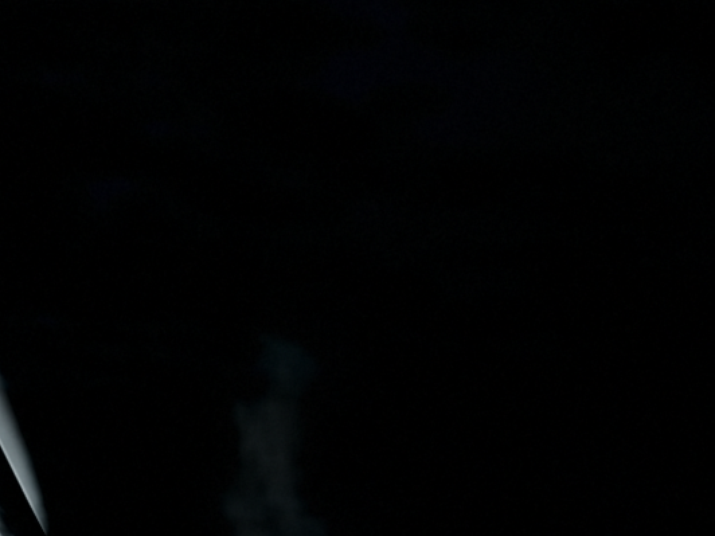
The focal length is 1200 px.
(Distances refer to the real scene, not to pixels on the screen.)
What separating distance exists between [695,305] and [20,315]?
0.080 feet

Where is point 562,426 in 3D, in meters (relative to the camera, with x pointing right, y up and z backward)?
(0.007, -0.006, -0.044)

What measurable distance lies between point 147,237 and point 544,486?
0.018m

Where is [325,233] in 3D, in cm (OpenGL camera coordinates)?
(-0.1, 0.1, -3.9)

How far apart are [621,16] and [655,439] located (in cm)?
1.7

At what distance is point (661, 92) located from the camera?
0.033 m

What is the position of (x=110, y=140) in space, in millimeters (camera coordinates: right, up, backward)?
(-8, 4, -38)

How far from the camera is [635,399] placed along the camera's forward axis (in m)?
0.042

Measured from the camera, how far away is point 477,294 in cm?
4.0

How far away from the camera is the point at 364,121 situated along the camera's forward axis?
1.41 inches

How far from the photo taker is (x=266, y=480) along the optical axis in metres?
0.049

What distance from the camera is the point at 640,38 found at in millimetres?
33

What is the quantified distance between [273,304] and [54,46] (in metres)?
0.012

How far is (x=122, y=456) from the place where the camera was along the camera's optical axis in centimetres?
5.0

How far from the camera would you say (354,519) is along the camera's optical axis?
50 millimetres

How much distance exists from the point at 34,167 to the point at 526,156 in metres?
0.016

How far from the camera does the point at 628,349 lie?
0.132 ft
